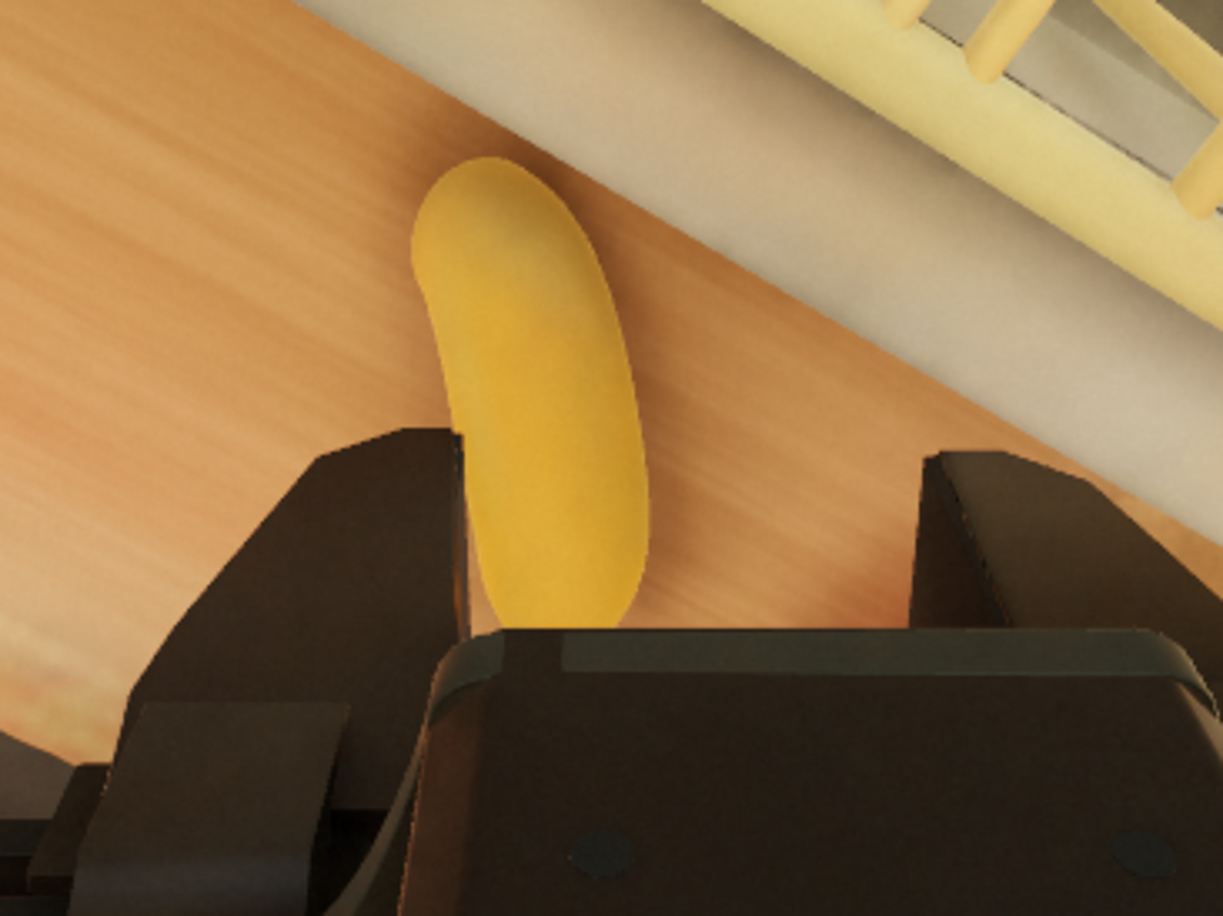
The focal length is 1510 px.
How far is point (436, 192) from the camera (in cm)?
20.8
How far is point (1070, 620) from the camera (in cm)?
9.6
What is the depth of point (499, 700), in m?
0.051
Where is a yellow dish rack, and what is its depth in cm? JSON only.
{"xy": [977, 125], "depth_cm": 12.6}
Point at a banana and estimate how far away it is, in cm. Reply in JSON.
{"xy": [519, 382], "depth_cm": 20.6}
